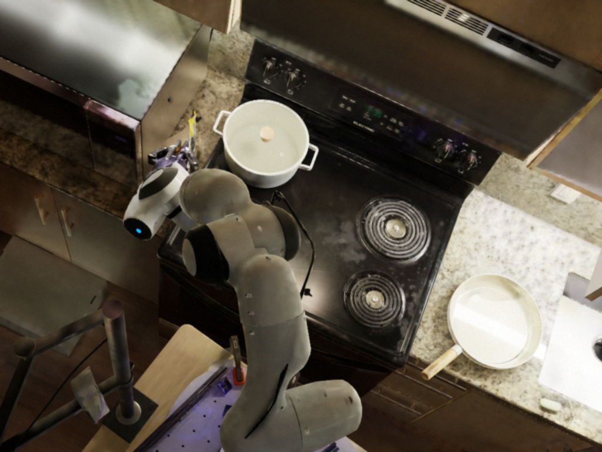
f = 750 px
The straight-line distance between the pot lid located at (247,134) and the white pot located at (263,183) is 15cm.
Checking the sink door located at (490,432) against the point at (339,303), the farther from the camera turns out to be the sink door located at (490,432).
Of the two, the pot lid located at (247,134) and the drawer located at (387,395), the farther is the drawer.
Of the point at (57,19) and the point at (173,315), the camera is farther from the point at (173,315).
